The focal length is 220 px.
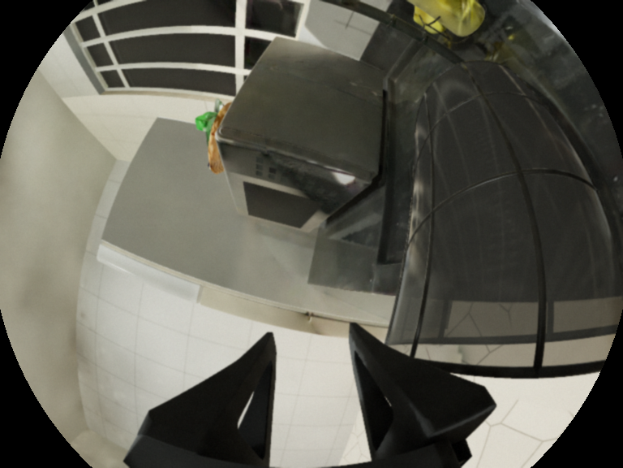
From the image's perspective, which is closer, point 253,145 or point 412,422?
point 412,422

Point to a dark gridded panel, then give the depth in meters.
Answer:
(495, 252), 0.078 meters

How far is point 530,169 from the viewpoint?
0.243ft

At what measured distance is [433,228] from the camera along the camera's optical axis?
130mm

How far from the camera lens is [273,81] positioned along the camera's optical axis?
14.64 inches

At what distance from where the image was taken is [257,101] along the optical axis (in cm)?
35.5

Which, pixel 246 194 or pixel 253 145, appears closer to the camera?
pixel 253 145

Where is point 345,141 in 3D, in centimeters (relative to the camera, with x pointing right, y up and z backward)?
(6.2, 17.0, -38.1)

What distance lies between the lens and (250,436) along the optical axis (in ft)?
0.203

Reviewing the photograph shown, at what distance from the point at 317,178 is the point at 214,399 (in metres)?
0.383

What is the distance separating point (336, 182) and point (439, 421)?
39.2cm

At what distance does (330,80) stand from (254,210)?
1.492 feet

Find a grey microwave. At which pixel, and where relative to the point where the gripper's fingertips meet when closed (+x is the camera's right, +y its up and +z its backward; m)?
[298,162], offset (-0.021, 0.171, -0.250)

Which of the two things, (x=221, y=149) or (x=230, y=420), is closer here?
(x=230, y=420)

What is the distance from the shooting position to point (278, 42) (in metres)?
0.400

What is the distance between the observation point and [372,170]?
0.384 metres

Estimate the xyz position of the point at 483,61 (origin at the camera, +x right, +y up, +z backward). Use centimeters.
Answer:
(20.0, 20.0, -14.2)

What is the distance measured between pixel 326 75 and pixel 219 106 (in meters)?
0.426

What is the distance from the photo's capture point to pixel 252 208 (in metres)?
0.675
